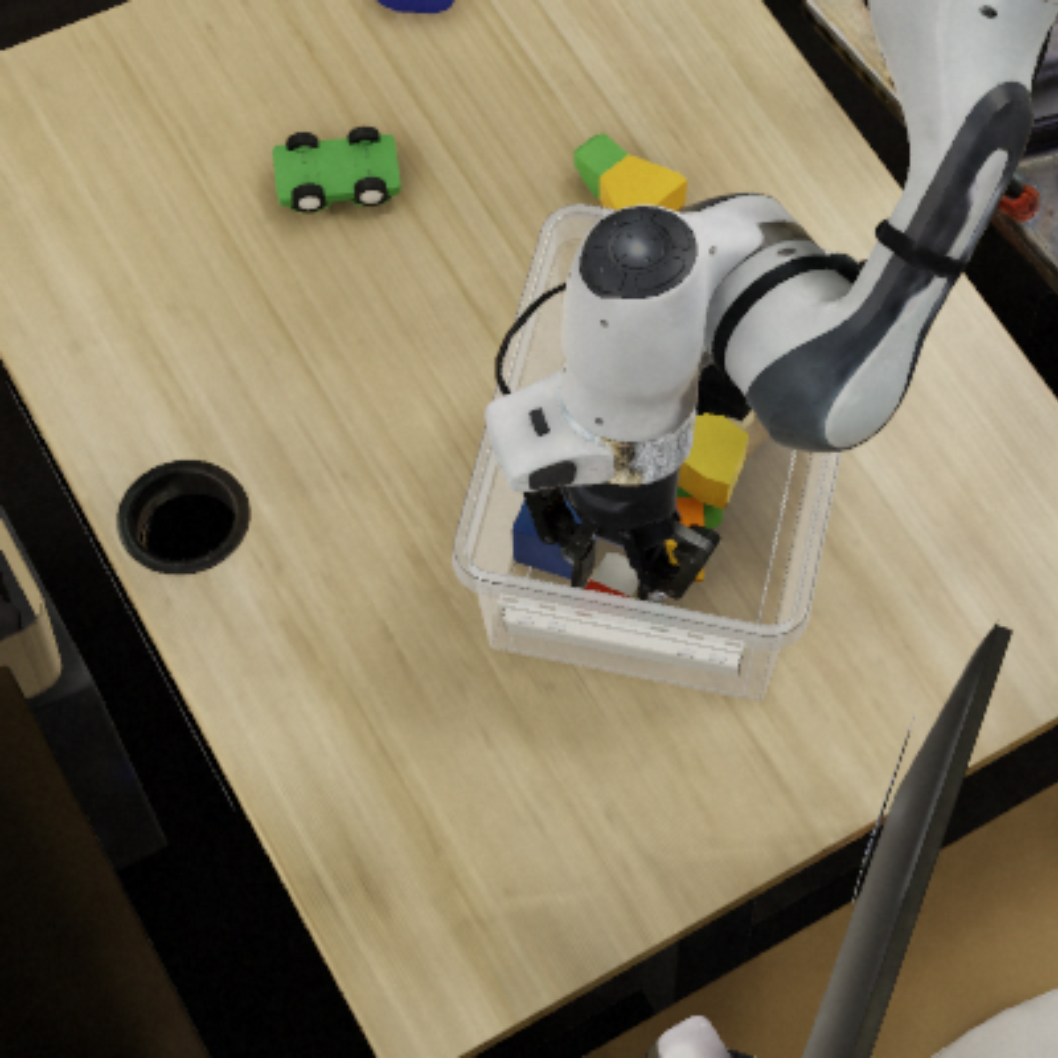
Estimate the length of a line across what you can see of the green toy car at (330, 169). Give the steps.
Real size ≈ 9.3 cm
Edge pixels: (275, 176), (396, 162)
Size in the image = √((396 − 275)² + (176 − 162)²) = 122 px
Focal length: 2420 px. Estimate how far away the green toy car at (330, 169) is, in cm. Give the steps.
Distance = focal length × real size / size in the image = 2420 × 9.3 / 122 = 184.5 cm
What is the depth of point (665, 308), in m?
1.42
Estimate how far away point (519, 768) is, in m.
1.69
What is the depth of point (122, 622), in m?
2.69
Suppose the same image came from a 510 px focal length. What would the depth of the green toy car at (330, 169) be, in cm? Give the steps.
Distance = focal length × real size / size in the image = 510 × 9.3 / 122 = 38.9 cm
